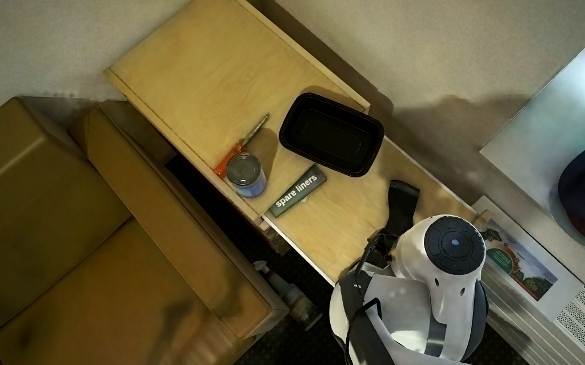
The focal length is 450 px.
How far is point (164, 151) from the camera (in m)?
1.648
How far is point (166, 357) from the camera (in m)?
1.194
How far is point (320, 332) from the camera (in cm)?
163.1
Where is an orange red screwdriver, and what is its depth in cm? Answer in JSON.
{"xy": [217, 169], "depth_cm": 101.4}
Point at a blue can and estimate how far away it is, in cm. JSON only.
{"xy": [259, 186], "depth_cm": 96.6}
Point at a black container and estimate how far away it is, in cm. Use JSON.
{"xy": [359, 135], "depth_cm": 104.8}
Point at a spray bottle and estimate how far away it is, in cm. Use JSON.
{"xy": [295, 296], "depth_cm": 159.1}
